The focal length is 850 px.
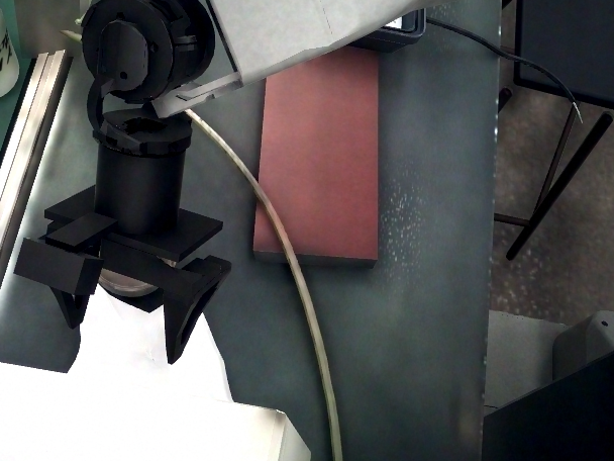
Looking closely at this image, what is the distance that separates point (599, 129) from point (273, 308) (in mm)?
820

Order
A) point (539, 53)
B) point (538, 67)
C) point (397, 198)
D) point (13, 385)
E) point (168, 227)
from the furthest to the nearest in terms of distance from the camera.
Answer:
point (539, 53) → point (538, 67) → point (397, 198) → point (168, 227) → point (13, 385)

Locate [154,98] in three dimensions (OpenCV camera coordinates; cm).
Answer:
(-9.1, -7.9, 50.6)

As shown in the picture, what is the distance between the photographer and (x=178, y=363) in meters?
0.663

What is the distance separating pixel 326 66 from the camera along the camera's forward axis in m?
0.807

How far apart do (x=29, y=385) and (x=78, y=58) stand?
37.8cm

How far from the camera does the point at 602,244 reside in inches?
69.02

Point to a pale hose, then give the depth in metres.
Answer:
(244, 171), 0.735 metres

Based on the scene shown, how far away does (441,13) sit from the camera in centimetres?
89.3

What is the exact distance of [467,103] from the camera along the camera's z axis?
2.800ft

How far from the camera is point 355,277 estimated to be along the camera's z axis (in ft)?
2.461

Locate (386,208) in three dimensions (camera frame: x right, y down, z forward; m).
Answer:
(0.073, -0.020, 0.785)

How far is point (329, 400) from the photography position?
0.677 metres

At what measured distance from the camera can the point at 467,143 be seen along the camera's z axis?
834 millimetres

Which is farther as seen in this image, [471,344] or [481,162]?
[481,162]

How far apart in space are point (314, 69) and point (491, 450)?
1.978 ft

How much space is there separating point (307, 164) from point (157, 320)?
0.199 meters

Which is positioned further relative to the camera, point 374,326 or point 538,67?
point 538,67
